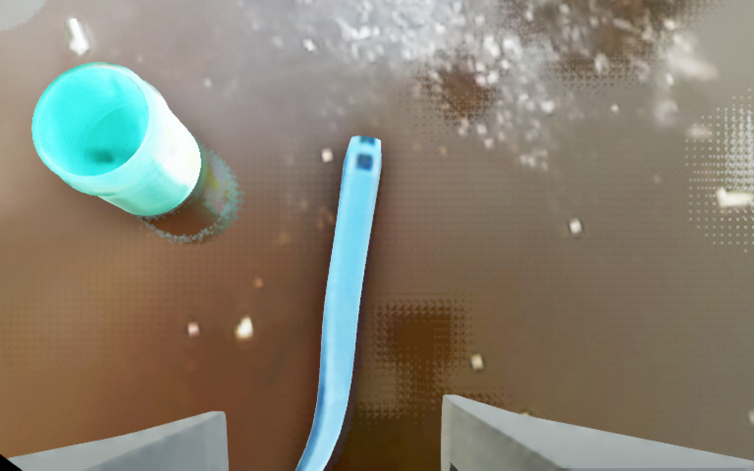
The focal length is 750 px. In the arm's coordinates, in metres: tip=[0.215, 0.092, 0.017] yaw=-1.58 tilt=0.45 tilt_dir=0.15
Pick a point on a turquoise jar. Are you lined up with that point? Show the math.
Turquoise jar: pixel (159, 162)
Spot straight below the gripper: (371, 418)
Gap right in the image ≈ -0.055 m
Gap up in the image ≈ 0.069 m
Image right, in the arm's axes = (cos(yaw), sin(yaw)) = (cos(-1.58), sin(-1.58)) = (-0.009, -1.000)
Image up, in the arm's axes = (-sin(yaw), cos(yaw)) = (1.000, -0.009)
Move = gap right × image right + gap up × image up = -0.055 × (-0.009, -1.000) + 0.069 × (1.000, -0.009) = (0.069, 0.054) m
Goal = tip + move = (0.215, 0.092) + (0.069, 0.054) = (0.284, 0.146) m
Length of the move = √(0.069² + 0.054²) = 0.088 m
Lined up (within 0.02 m)? 0.088 ≥ 0.02, so no
